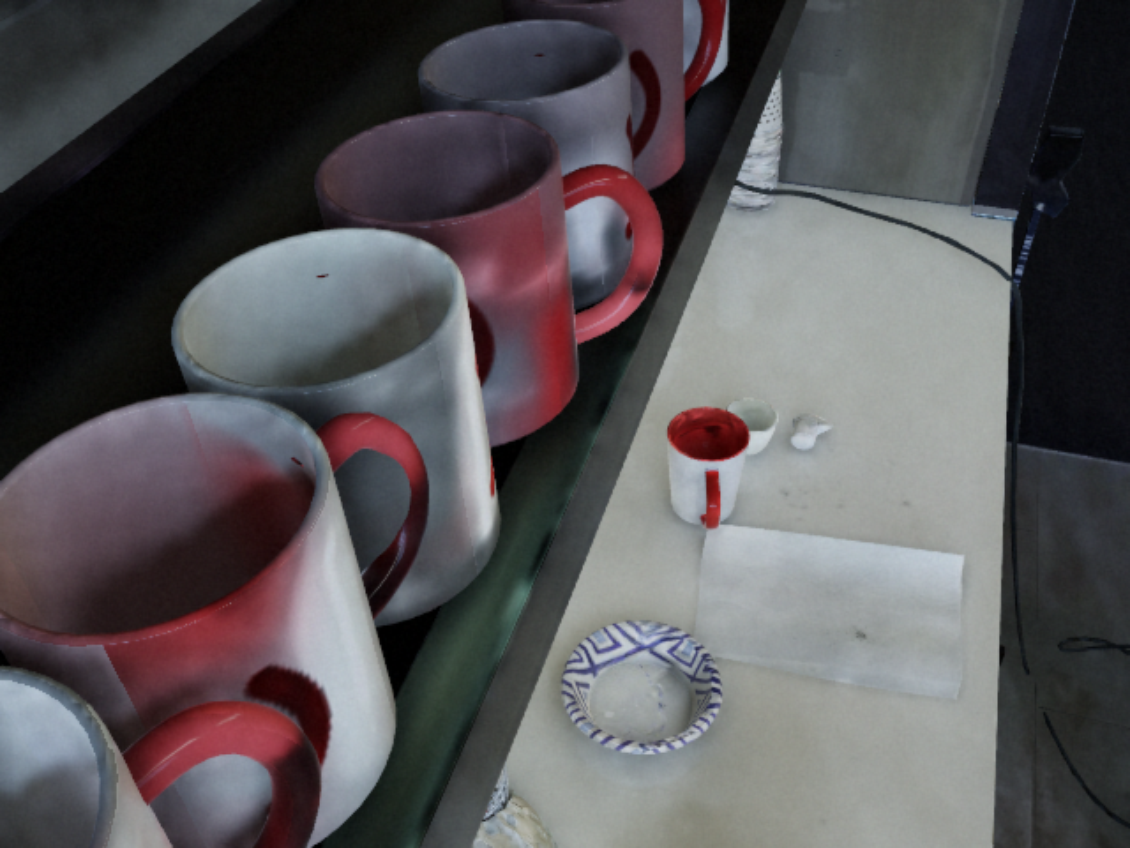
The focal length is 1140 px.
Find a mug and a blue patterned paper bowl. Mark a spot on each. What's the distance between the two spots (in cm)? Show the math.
Mug: at (251, 315), depth ≈ 35.1 cm
Blue patterned paper bowl: at (624, 675), depth ≈ 112.7 cm
Difference across the image ≈ 32.1 cm
Depth difference = 112.7 − 35.1 = 77.6 cm
Distance = √(difference across the image² + depth difference²) = √(32.1² + 77.6²) = 84.0 cm
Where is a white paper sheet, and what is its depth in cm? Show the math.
Pixel: (896, 629)
Edge pixels: (699, 592), (960, 627)
Size in pixels = √((960 − 699)² + (627 − 592)²) = 263 px
Physical size ≈ 26.6 cm
Depth = focal length × physical size / size in pixels = 1140 × 26.6 / 263 = 115.3 cm
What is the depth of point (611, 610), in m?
1.19
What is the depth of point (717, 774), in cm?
104.4
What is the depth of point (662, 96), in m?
0.52
